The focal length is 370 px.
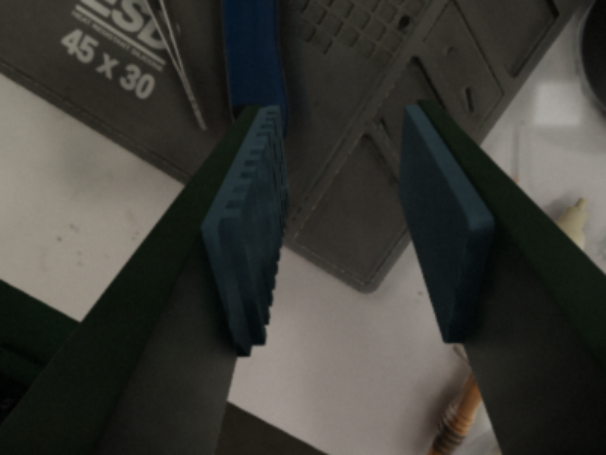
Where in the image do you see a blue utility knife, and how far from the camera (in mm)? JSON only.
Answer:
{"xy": [247, 23], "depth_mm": 137}

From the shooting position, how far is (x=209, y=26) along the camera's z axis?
5.97 inches

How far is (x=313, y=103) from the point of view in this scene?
0.155 m

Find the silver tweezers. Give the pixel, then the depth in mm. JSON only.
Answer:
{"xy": [182, 62], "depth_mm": 150}

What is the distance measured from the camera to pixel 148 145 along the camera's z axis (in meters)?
0.166

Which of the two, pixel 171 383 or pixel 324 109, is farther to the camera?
pixel 324 109

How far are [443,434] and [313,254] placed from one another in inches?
4.25

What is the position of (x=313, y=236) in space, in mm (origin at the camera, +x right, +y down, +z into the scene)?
(7, 3, 169)

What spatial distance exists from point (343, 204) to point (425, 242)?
0.101m

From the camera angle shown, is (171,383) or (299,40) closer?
(171,383)

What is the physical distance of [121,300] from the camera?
35 millimetres

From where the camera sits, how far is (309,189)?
16.4cm

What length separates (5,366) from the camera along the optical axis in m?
0.771

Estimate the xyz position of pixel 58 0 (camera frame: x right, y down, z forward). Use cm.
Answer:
(-9.6, -9.2, 15.5)

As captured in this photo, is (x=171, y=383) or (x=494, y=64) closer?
(x=171, y=383)

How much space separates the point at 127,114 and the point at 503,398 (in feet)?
0.557

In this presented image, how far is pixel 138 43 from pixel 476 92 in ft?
0.461

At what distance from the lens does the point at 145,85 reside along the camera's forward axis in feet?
0.524

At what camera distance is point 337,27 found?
0.147 metres
